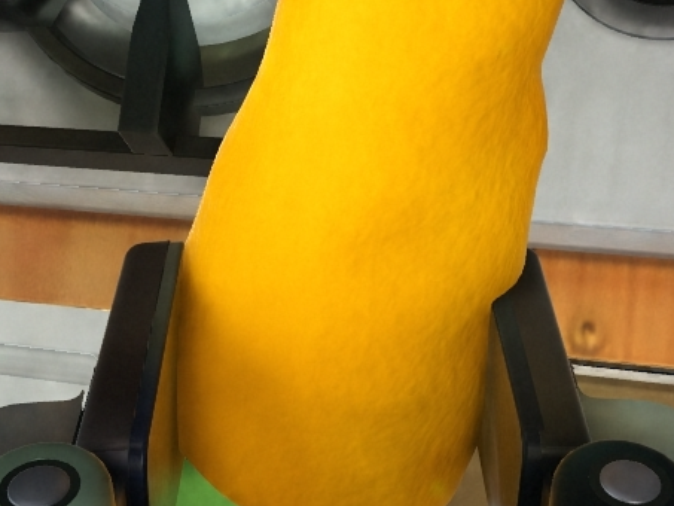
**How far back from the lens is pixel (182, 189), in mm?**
251 millimeters or so.

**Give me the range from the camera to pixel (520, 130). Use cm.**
It's roughly 11.5 centimeters from the lens.

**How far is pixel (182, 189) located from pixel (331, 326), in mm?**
Roughly 143 millimeters.

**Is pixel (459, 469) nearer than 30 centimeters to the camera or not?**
yes

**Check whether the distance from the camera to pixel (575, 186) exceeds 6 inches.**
yes

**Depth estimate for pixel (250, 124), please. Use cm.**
It's 12.0 centimeters away.

